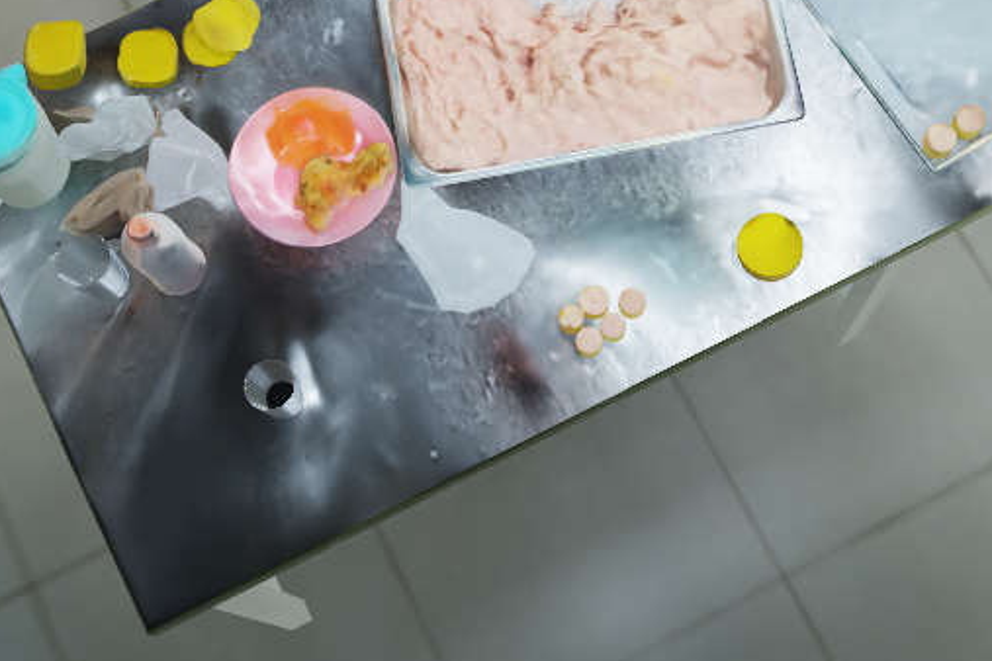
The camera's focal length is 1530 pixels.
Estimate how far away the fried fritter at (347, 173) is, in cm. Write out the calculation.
Real size ~ 14.5 cm
Edges: (300, 209), (387, 143)
Apparent size = sqrt((387 - 300)**2 + (209 - 143)**2) = 109 px
Distance from the camera = focal length * real size / apparent size = 1530 * 14.5 / 109 = 203.5 cm
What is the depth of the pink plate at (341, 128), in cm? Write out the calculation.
Real size ~ 22.3 cm
Edges: (313, 88), (313, 247)
Apparent size = 247 - 88 = 159 px
Distance from the camera = focal length * real size / apparent size = 1530 * 22.3 / 159 = 214.6 cm
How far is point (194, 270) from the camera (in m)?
1.993
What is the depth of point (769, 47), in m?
2.037
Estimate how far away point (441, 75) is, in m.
2.054
